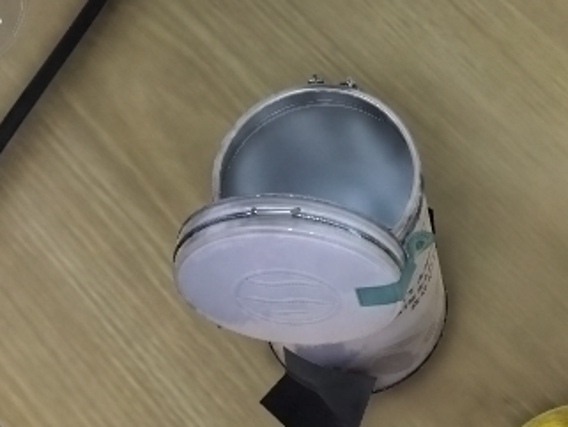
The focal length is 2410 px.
Depth reading at the spot at pixel (25,178)? A rough figure will do. 122 centimetres
Depth reading at the white canister at (276,252)? A rough figure will do. 93 centimetres
Depth reading at the spot at pixel (538,39)? A rough figure will do. 122 centimetres
Depth reading at the spot at pixel (390,112)? A rough figure will do. 103 centimetres
Depth reading at the spot at pixel (229,48)? A rough figure will do. 124 centimetres
Depth reading at the spot at pixel (292,215)? A rough figure will do. 92 centimetres
